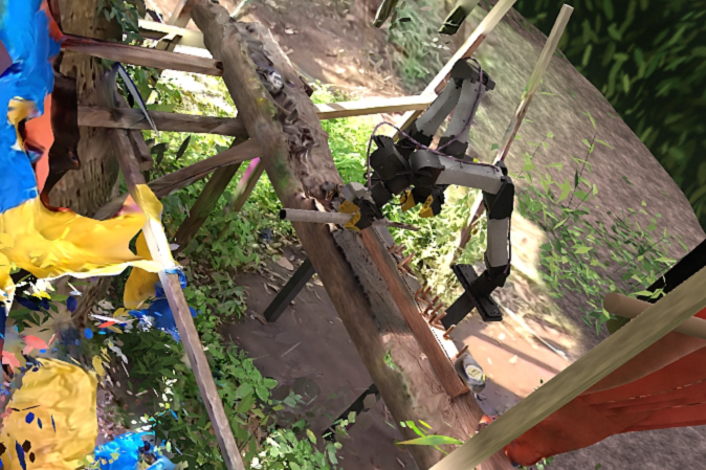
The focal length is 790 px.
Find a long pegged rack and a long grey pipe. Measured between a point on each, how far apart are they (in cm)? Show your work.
Long pegged rack: pixel (397, 284), depth ≈ 210.3 cm
Long grey pipe: pixel (289, 215), depth ≈ 182.6 cm
Difference in the image plane ≈ 29.7 cm
Depth difference = 210.3 − 182.6 = 27.7 cm
Distance = √(difference in the image plane² + depth difference²) = √(29.7² + 27.7²) = 40.6 cm
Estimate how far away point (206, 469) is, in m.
2.29
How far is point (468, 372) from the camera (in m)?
1.94
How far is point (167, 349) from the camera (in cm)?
253.9
